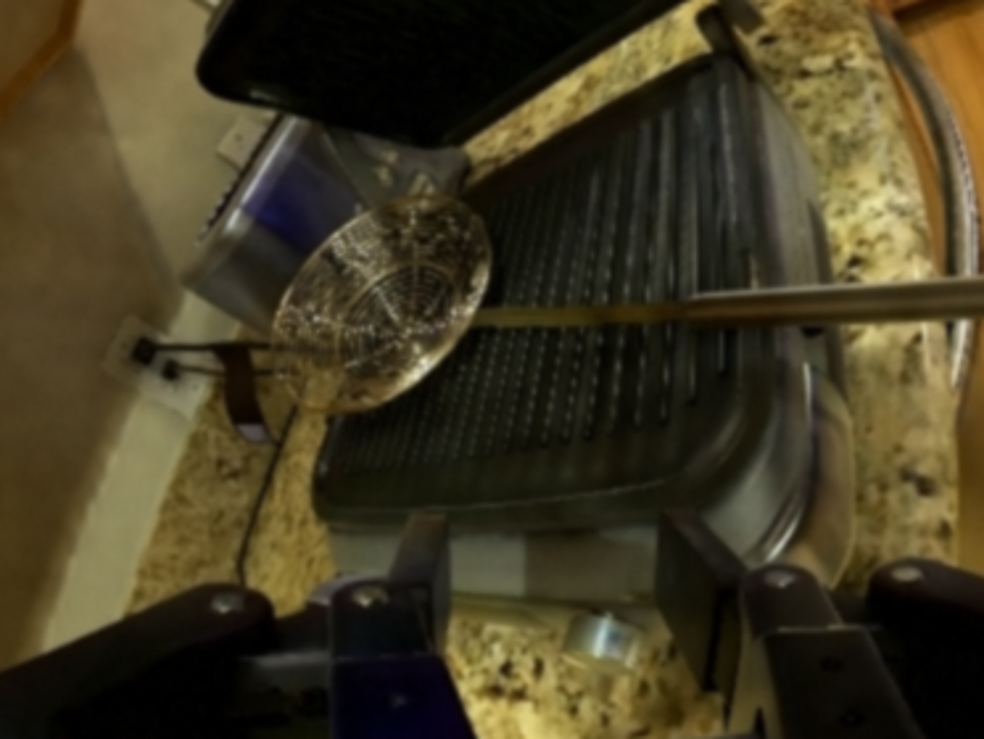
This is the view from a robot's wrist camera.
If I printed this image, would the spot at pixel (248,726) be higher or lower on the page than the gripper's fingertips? Lower
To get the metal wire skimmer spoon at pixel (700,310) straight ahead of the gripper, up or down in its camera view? Up
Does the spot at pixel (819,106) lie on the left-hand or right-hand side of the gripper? Right
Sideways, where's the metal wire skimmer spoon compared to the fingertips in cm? Right: 5.2 cm
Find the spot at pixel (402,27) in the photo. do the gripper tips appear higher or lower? Lower
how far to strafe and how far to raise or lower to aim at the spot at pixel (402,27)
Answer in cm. Left: 7.4 cm and up: 22.5 cm
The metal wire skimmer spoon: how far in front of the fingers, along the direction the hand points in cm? Around 6.9 cm
